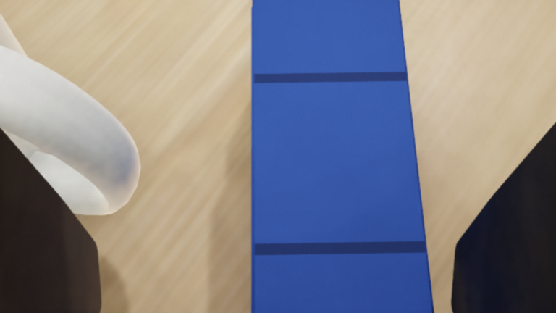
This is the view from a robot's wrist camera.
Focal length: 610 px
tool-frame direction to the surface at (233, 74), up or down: up
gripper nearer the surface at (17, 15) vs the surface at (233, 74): surface at (233, 74)
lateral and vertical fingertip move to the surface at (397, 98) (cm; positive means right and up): +2.2, +2.6
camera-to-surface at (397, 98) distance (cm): 11.0
